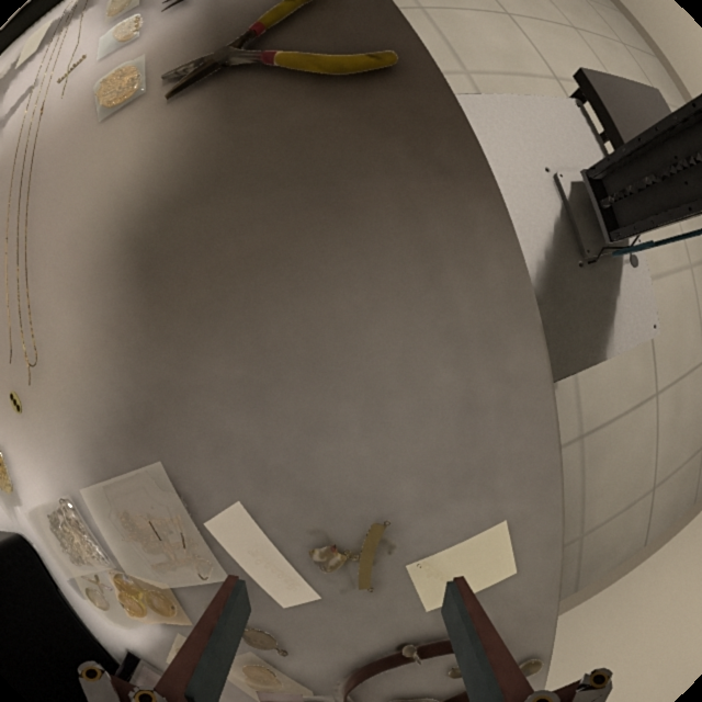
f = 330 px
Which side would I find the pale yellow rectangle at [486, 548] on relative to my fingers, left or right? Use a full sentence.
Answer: Horizontally, the pale yellow rectangle at [486, 548] is offset from the gripper to the right.
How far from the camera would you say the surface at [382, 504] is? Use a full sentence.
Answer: The camera is separated from the surface at [382, 504] by 13.1 centimetres.
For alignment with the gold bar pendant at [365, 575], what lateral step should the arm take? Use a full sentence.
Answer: The horizontal offset in the image from the tool tip to the gold bar pendant at [365, 575] is 0.9 centimetres to the right.
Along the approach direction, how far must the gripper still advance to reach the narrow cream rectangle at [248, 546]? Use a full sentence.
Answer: Depth-wise, along the approach, the narrow cream rectangle at [248, 546] lies in front of the fingers by 1.2 centimetres.
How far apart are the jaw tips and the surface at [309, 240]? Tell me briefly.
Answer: Distance from the fingertips to the surface at [309, 240]: 14.4 centimetres.
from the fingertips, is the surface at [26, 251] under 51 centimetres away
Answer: yes
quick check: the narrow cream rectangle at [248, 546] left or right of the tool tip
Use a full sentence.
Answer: Relative to my fingers, the narrow cream rectangle at [248, 546] is on my left.
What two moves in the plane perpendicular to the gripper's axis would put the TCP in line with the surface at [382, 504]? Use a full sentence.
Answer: The sideways and vertical offset from the gripper's axis to the surface at [382, 504] is 1.6 centimetres to the right and 3.3 centimetres up.
